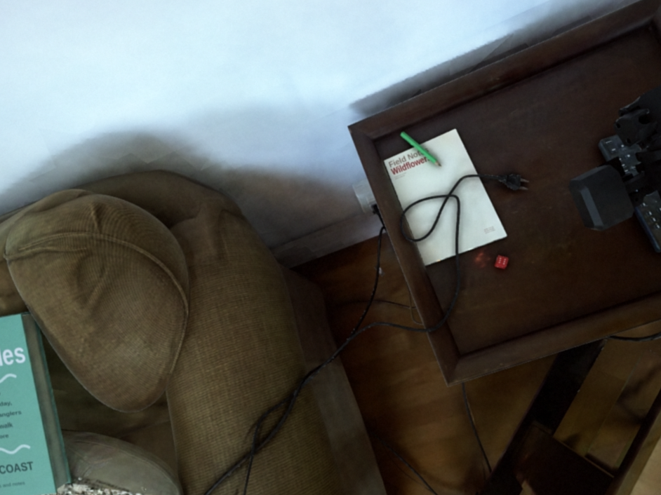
Quick check: how far is the white book at column 405, row 174 from the black cable at column 508, row 179, in inches? Tell me briefly.
Roughly 5.9 in in a straight line.

Quick check: how far is the surface at column 557, row 366 from the surface at column 621, row 304, in inches? Tell me briefly.
Roughly 22.0 in in a straight line.

Quick check: how far is the surface at column 64, row 300 from the surface at column 187, row 423, in inches? Tell me briefly.
Roughly 9.5 in in a straight line.

Quick check: how far is the surface at column 584, row 437 from the surface at column 167, row 205, in inches? Tell me briefly.
Roughly 45.7 in in a straight line.

Determine whether the white book at column 405, row 174 or the surface at column 621, row 304 is closer to the camera. Answer in a sentence.
The surface at column 621, row 304 is closer to the camera.

From the camera, how far is the black cable at column 508, row 179, in inches? Tell me briefly.
About 23.5 in from the camera.

